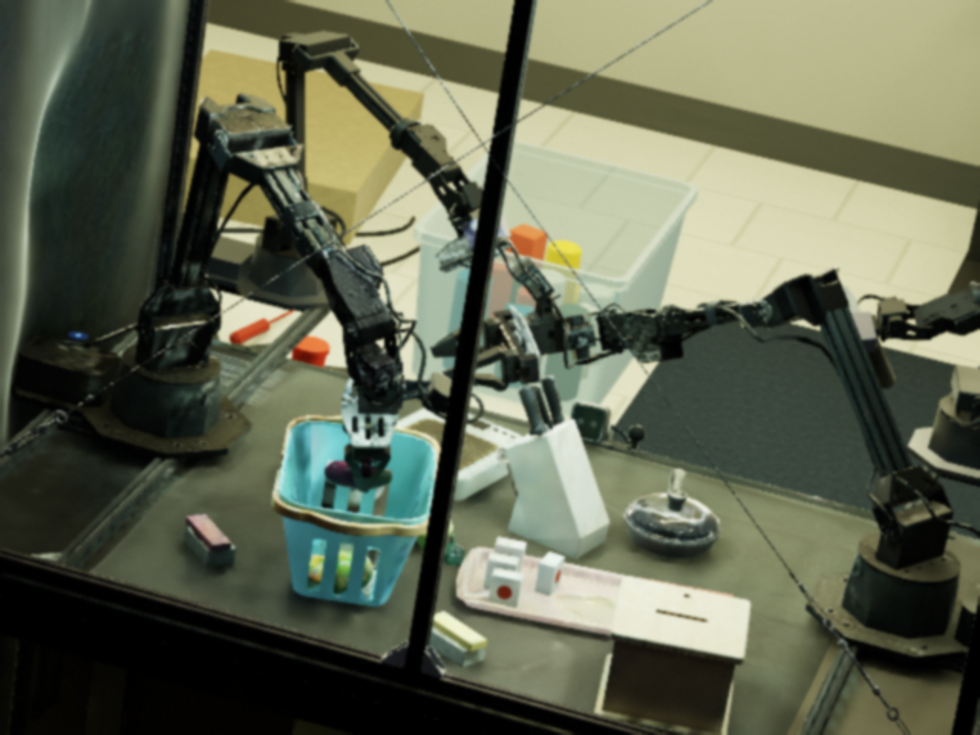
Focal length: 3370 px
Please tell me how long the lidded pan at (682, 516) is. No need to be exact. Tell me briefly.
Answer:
About 0.1 metres.
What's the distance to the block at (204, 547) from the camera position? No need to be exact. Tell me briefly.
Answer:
3.9 metres or so.
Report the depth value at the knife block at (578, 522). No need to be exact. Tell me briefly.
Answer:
Around 4.1 metres.
